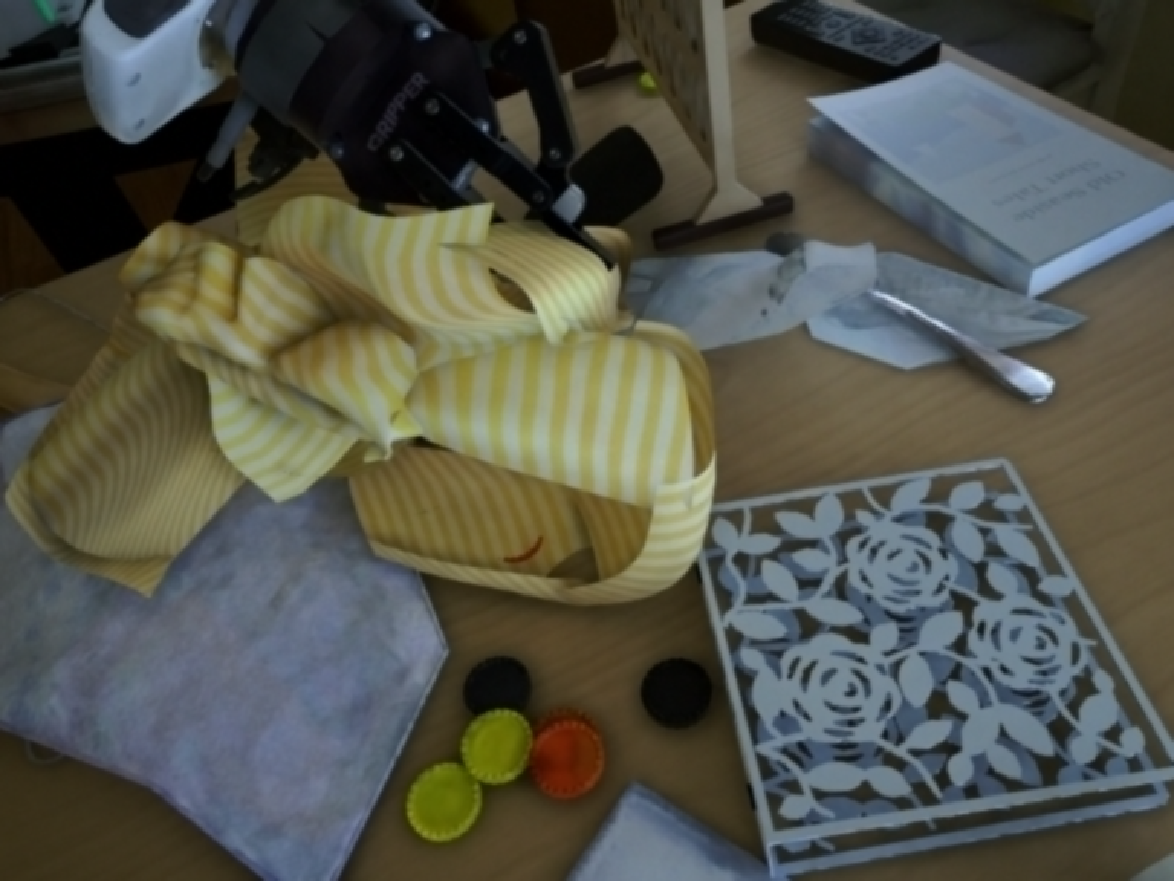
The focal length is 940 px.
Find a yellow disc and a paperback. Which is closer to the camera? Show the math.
Yellow disc: at (497, 734), depth: about 41.1 cm
Paperback: at (1067, 219), depth: about 55.2 cm
Depths: 41.1 < 55.2
Answer: yellow disc
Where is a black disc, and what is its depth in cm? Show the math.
Pixel: (491, 692)
Opposite edges: (463, 689), (531, 682)
Size in the image = sqrt((531 - 463)^2 + (689 - 682)^2) = 68 px
Actual size: about 3.2 cm
Distance from the camera = focal length * actual size / size in the image = 940 * 3.2 / 68 = 44.2 cm
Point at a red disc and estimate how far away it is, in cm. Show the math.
Pixel: (575, 744)
Opposite edges: (566, 721), (566, 798)
Size in the image = 798 - 721 = 77 px
Actual size: about 3.2 cm
Distance from the camera = focal length * actual size / size in the image = 940 * 3.2 / 77 = 39.1 cm
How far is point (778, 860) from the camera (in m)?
0.366
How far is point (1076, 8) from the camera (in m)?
1.476
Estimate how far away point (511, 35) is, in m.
0.383
